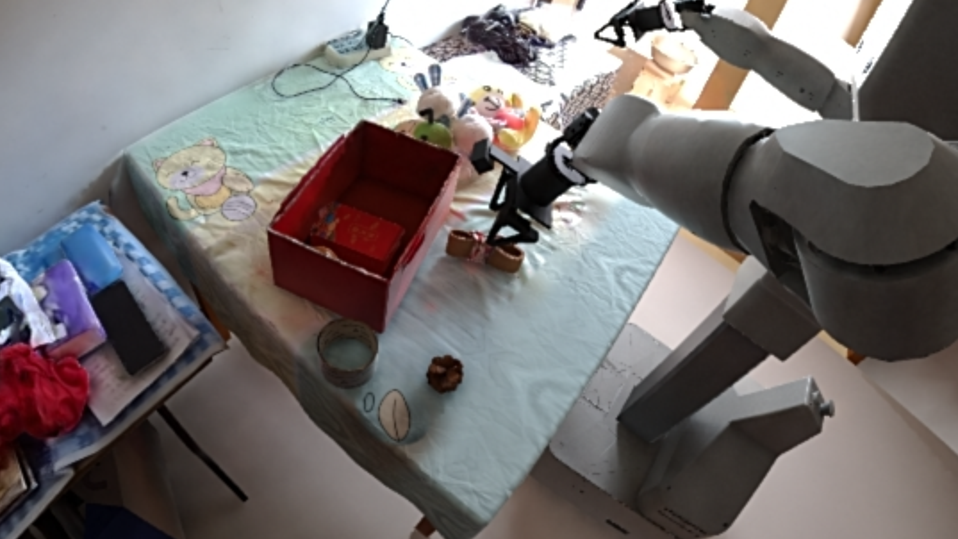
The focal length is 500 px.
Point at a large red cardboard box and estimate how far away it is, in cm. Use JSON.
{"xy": [382, 174], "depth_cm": 86.0}
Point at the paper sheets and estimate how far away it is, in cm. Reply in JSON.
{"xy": [111, 384], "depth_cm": 54.4}
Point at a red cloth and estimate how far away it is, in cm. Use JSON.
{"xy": [27, 406], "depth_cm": 43.4}
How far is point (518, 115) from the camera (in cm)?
100.7
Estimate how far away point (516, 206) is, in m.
0.645
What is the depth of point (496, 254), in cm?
78.3
